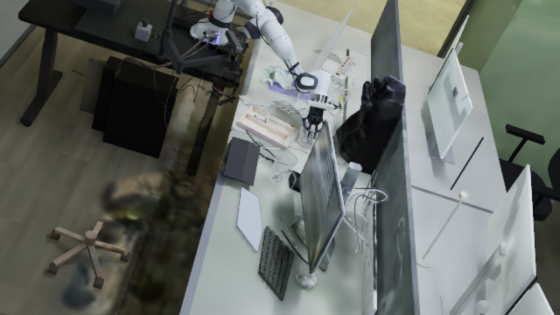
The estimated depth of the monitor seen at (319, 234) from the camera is two hundred eighty-nine centimetres.
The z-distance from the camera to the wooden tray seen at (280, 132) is three hundred seventy-four centimetres.
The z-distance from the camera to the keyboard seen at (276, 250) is three hundred seven centimetres.
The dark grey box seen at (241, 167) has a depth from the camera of three hundred thirty-seven centimetres.
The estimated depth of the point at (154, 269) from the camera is three hundred seventy-five centimetres.
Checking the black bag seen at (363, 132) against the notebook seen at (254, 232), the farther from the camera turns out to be the black bag.
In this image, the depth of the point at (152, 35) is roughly three hundred ninety-three centimetres.
